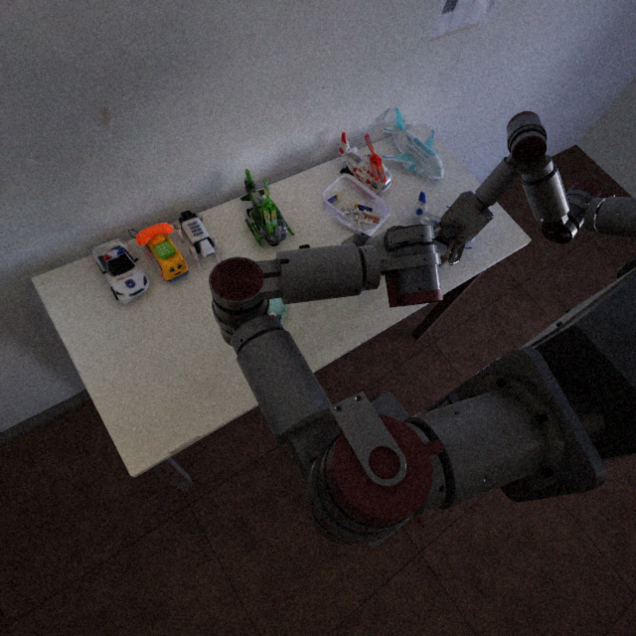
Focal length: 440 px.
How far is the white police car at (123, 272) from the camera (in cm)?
105.3
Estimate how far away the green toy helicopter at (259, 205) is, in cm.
109.1
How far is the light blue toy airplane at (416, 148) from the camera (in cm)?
128.9
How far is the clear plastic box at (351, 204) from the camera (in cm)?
119.5
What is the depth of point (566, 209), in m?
0.962
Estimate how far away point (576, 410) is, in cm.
51.5
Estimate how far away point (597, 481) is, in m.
0.445
